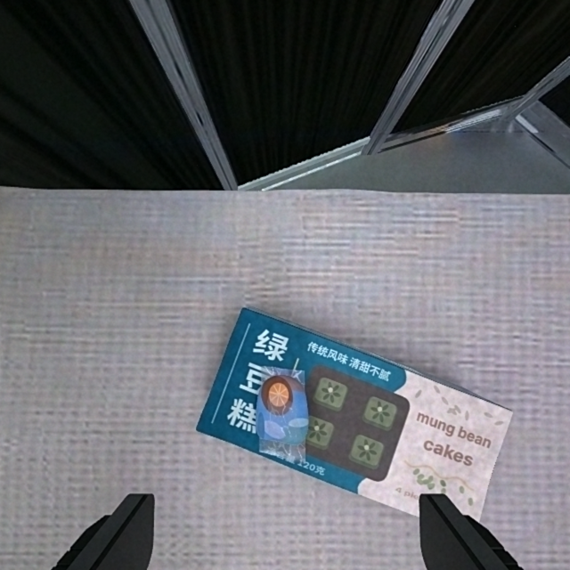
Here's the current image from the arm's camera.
The move that takes the tool tip to the surface at (244,326), in its own frame, is 30mm to the left, 52mm up and 100mm forward.
I need to move sideways to line up with the small blue packet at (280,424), and the move is 3mm to the left.
For a straight-on approach to the surface at (268,394), shift the end effector 12mm to the left and 7mm up.
The distance separating the surface at (452,498) from the fingertips is 169mm.
The z-distance from the camera to the small blue packet is 176mm.
